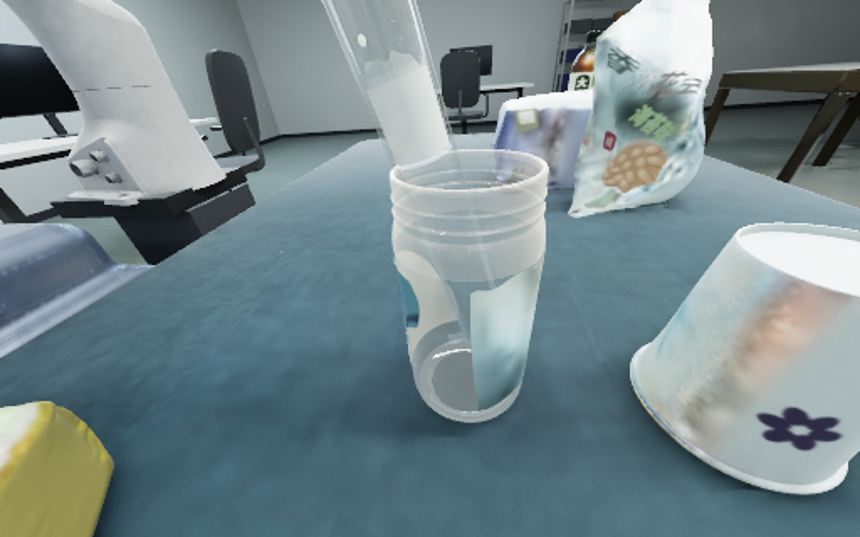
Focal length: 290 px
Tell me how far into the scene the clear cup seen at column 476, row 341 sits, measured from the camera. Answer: 101 mm
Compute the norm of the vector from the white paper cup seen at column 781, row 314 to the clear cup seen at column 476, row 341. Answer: 96 mm
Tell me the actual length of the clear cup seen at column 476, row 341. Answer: 118 mm
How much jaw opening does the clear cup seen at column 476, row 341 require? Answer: 50 mm
